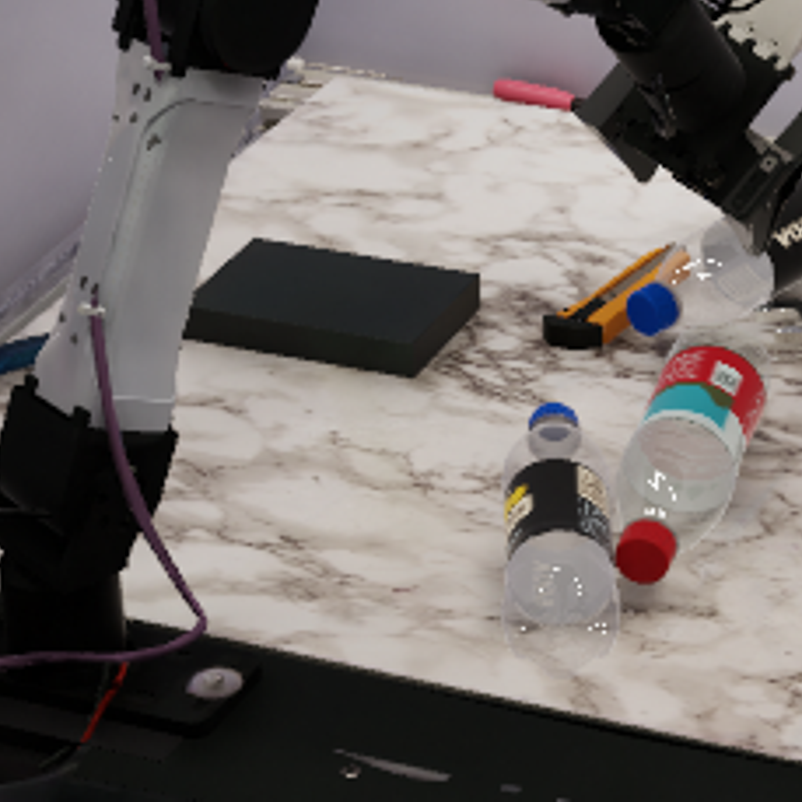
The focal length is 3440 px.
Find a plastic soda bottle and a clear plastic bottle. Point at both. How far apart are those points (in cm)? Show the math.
Plastic soda bottle: at (583, 604), depth ≈ 179.3 cm
Clear plastic bottle: at (681, 436), depth ≈ 193.3 cm
Gap across the image ≈ 9.2 cm
Depth gap = 193.3 - 179.3 = 14.0 cm
Distance = √(gap across the image² + depth gap²) = √(9.2² + 14.0²) = 16.8 cm
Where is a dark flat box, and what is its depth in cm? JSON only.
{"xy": [271, 313], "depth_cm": 214.1}
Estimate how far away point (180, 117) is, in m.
1.725
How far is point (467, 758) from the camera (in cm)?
175.6
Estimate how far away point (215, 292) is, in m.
2.166
